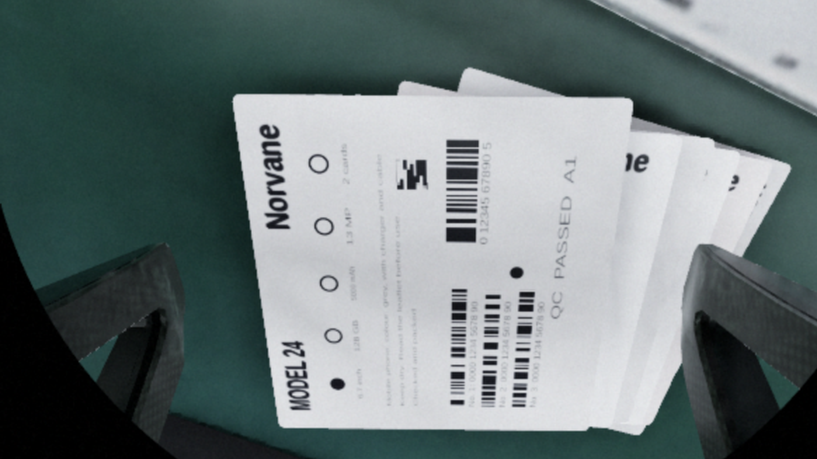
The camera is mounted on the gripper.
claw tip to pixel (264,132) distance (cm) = 4.0
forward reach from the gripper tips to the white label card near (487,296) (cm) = 1.2
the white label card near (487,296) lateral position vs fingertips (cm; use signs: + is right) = 1.2
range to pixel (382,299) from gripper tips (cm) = 2.2
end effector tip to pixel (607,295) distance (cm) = 4.3
